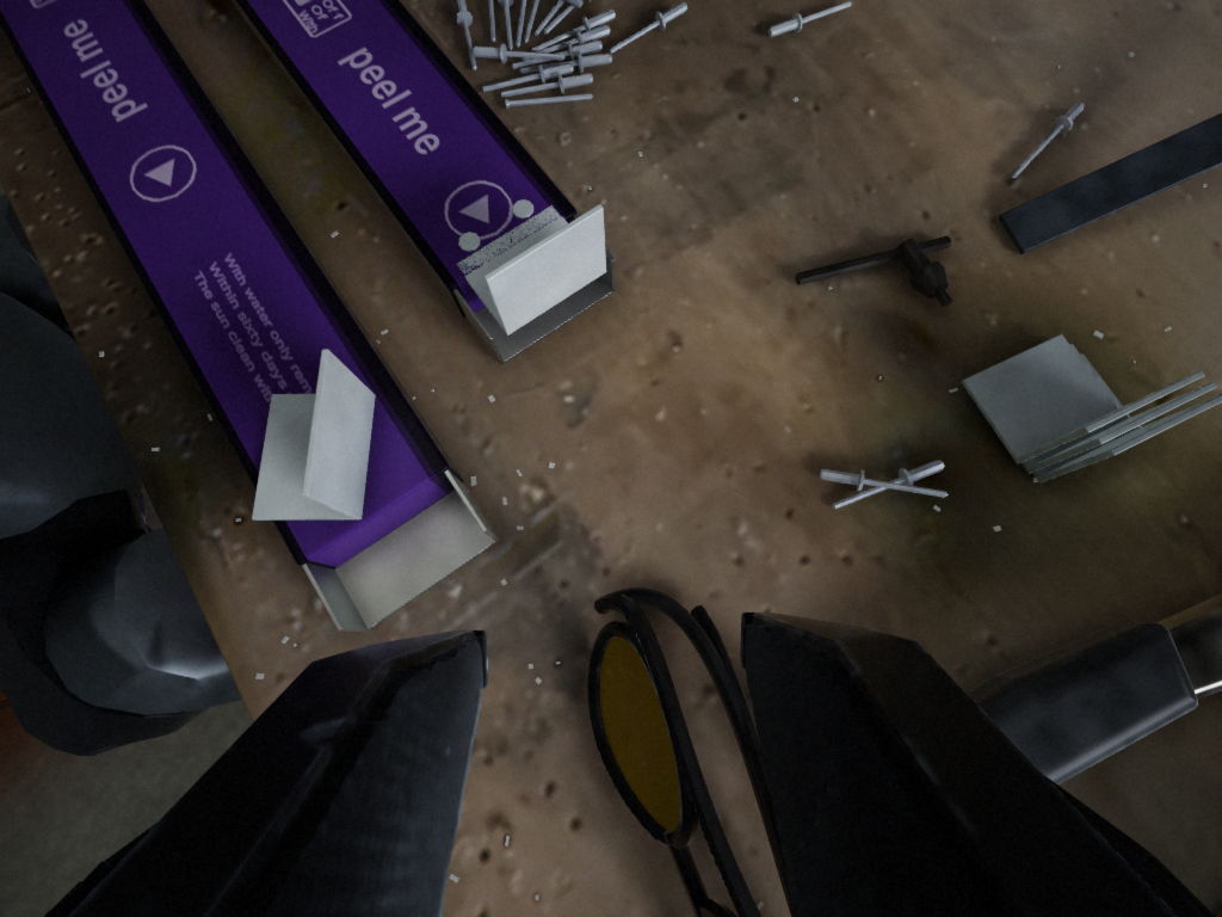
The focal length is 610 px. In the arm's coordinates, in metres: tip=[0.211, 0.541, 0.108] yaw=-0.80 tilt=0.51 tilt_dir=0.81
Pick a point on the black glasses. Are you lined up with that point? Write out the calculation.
Black glasses: at (659, 786)
Where the gripper would land: (619, 636)
Gap right in the image ≈ 0.011 m
Gap up in the image ≈ -0.042 m
Image right, in the arm's axes = (cos(yaw), sin(yaw)) = (cos(-0.80), sin(-0.80)) = (0.697, -0.717)
Image up, in the arm's axes = (-sin(yaw), cos(yaw)) = (0.717, 0.697)
Move = gap right × image right + gap up × image up = 0.011 × (0.697, -0.717) + (-0.042) × (0.717, 0.697) = (-0.022, -0.037) m
Goal = tip + move = (0.211, 0.541) + (-0.022, -0.037) = (0.189, 0.504) m
Length of the move = √((-0.022)² + (-0.037)²) = 0.043 m
Lined up (within 0.02 m)? 0.043 ≥ 0.02, so no
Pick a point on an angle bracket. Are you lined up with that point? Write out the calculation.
Angle bracket: at (298, 448)
Where the gripper would land: (619, 636)
Gap right in the image ≈ -0.103 m
Gap up in the image ≈ 0.058 m
Image right, in the arm's axes = (cos(yaw), sin(yaw)) = (cos(-0.80), sin(-0.80)) = (0.697, -0.717)
Image up, in the arm's axes = (-sin(yaw), cos(yaw)) = (0.717, 0.697)
Move = gap right × image right + gap up × image up = -0.103 × (0.697, -0.717) + 0.058 × (0.717, 0.697) = (-0.030, 0.114) m
Goal = tip + move = (0.211, 0.541) + (-0.030, 0.114) = (0.181, 0.655) m
Length of the move = √((-0.030)² + 0.114²) = 0.118 m
Lined up (within 0.02 m)? 0.118 ≥ 0.02, so no
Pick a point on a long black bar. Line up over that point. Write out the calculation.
Long black bar: at (1019, 222)
Where the gripper would land: (619, 636)
Gap right in the image ≈ 0.155 m
Gap up in the image ≈ 0.153 m
Image right, in the arm's axes = (cos(yaw), sin(yaw)) = (cos(-0.80), sin(-0.80)) = (0.697, -0.717)
Image up, in the arm's axes = (-sin(yaw), cos(yaw)) = (0.717, 0.697)
Move = gap right × image right + gap up × image up = 0.155 × (0.697, -0.717) + 0.153 × (0.717, 0.697) = (0.218, -0.004) m
Goal = tip + move = (0.211, 0.541) + (0.218, -0.004) = (0.429, 0.537) m
Length of the move = √(0.218² + (-0.004)²) = 0.218 m
Lined up to begin with (within 0.02 m)? 0.218 ≥ 0.02, so no
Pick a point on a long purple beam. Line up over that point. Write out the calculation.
Long purple beam: at (507, 248)
Where the gripper would land: (619, 636)
Gap right in the image ≈ -0.039 m
Gap up in the image ≈ 0.132 m
Image right, in the arm's axes = (cos(yaw), sin(yaw)) = (cos(-0.80), sin(-0.80)) = (0.697, -0.717)
Image up, in the arm's axes = (-sin(yaw), cos(yaw)) = (0.717, 0.697)
Move = gap right × image right + gap up × image up = -0.039 × (0.697, -0.717) + 0.132 × (0.717, 0.697) = (0.067, 0.120) m
Goal = tip + move = (0.211, 0.541) + (0.067, 0.120) = (0.278, 0.661) m
Length of the move = √(0.067² + 0.120²) = 0.137 m
Lined up to begin with (within 0.02 m)? 0.137 ≥ 0.02, so no
